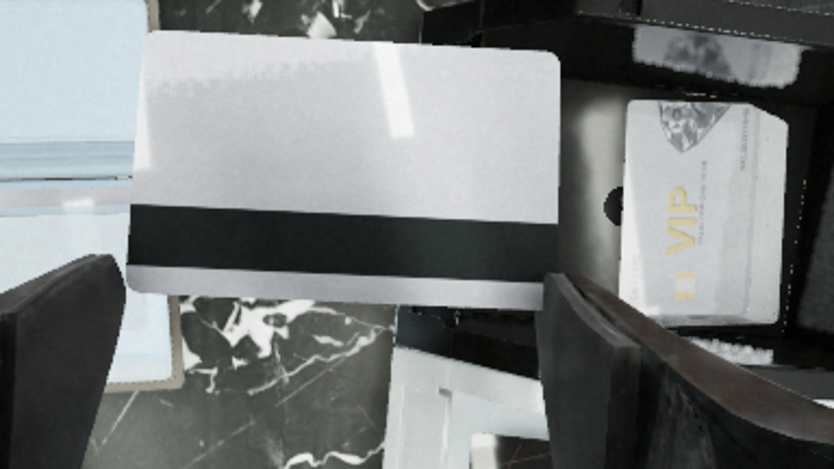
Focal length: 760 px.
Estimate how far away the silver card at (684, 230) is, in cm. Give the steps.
Real size: about 8.6 cm
Edge pixels: (681, 314), (691, 102)
Size in the image = sqrt((691 - 681)^2 + (314 - 102)^2) = 212 px
Depth = focal length * real size / size in the image = 760 * 8.6 / 212 = 30.8 cm
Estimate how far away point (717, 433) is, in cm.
8.8
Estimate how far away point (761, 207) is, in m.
0.315
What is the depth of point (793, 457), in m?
0.073
